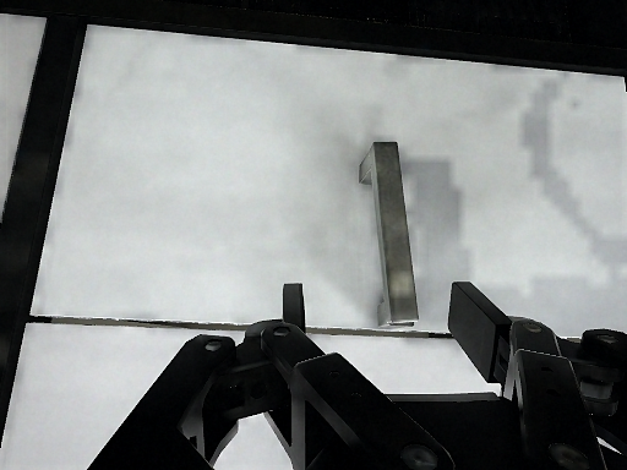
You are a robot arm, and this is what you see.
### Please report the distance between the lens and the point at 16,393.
18.7 cm.

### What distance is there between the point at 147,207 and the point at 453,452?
18.4 cm.

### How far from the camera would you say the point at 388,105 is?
24.2 cm.

